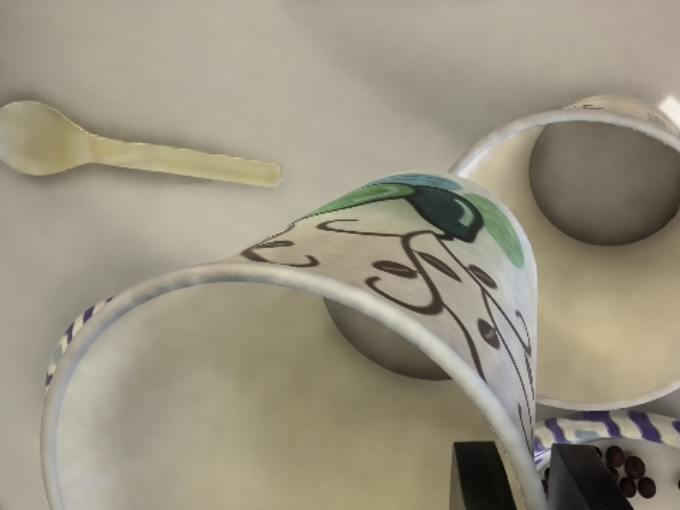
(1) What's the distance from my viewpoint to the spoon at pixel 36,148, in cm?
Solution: 44.2
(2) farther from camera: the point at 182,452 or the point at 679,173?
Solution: point at 679,173
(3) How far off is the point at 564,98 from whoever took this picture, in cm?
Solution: 35.5
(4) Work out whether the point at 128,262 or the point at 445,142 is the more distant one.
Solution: point at 128,262
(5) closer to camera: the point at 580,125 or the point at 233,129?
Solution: point at 580,125
